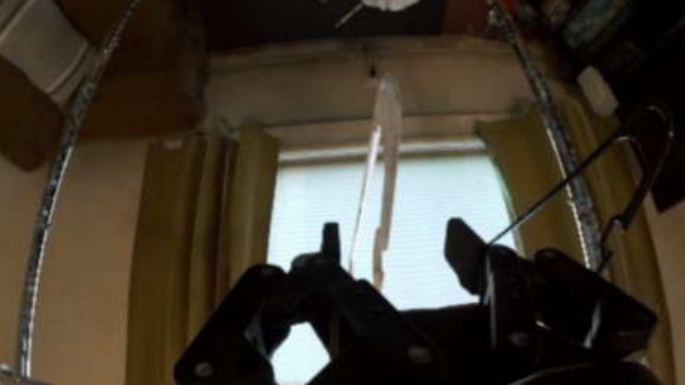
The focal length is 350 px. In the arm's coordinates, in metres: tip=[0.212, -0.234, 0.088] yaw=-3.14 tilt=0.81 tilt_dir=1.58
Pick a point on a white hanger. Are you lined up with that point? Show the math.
White hanger: pixel (379, 124)
Going straight down, the gripper lands at: (376, 103)
Gap right in the picture ~ 0.002 m
Gap up in the picture ~ -0.007 m
Picture right, in the arm's axes = (cos(yaw), sin(yaw)) = (cos(-3.14), sin(-3.14)) = (-1.000, -0.002)
Picture up, in the arm's axes = (-sin(yaw), cos(yaw)) = (0.002, -1.000)
Move = gap right * picture right + gap up * picture up = 0.002 * (-1.000, -0.002) + (-0.007) * (0.002, -1.000) = (-0.002, 0.007) m
New position = tip + move = (0.212, -0.234) + (-0.002, 0.007) = (0.210, -0.227) m
Length of the move = sqrt((-0.002)**2 + 0.007**2) = 0.007 m
Lined up (within 0.02 m)? 0.007 < 0.02, so yes
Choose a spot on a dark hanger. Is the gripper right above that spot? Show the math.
Dark hanger: pixel (652, 142)
Going straight down, the gripper lands at: (376, 103)
Gap right in the picture ~ 0.217 m
Gap up in the picture ~ 0.014 m (as if seen from straight overhead; perspective puts the point's pixel below the landing spot)
Picture right, in the arm's axes = (cos(yaw), sin(yaw)) = (cos(-3.14), sin(-3.14)) = (-1.000, -0.002)
Picture up, in the arm's axes = (-sin(yaw), cos(yaw)) = (0.002, -1.000)
Move = gap right * picture right + gap up * picture up = 0.217 * (-1.000, -0.002) + 0.014 * (0.002, -1.000) = (-0.217, -0.014) m
New position = tip + move = (0.212, -0.234) + (-0.217, -0.014) = (-0.005, -0.248) m
Length of the move = sqrt((-0.217)**2 + (-0.014)**2) = 0.217 m
Lined up (within 0.02 m)? 0.217 >= 0.02, so no
